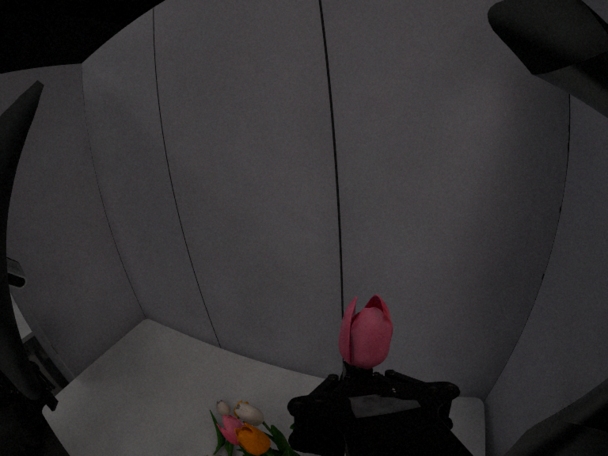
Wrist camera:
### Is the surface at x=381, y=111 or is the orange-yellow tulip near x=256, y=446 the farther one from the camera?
The surface at x=381, y=111

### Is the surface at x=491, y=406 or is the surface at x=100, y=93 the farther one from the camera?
The surface at x=100, y=93

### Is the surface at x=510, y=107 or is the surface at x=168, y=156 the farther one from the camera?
The surface at x=168, y=156

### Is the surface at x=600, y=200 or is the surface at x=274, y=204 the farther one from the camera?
The surface at x=274, y=204

